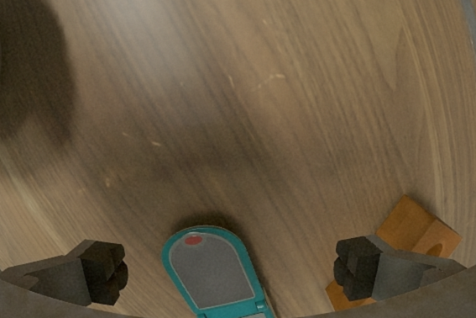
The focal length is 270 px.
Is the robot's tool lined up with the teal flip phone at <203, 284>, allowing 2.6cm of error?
no

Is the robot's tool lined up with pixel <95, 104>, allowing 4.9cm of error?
no

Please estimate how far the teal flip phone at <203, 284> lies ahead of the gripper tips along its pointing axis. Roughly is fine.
6cm

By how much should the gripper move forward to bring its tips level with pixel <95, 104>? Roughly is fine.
5cm

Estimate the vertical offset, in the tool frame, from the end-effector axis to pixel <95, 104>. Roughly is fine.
6cm up

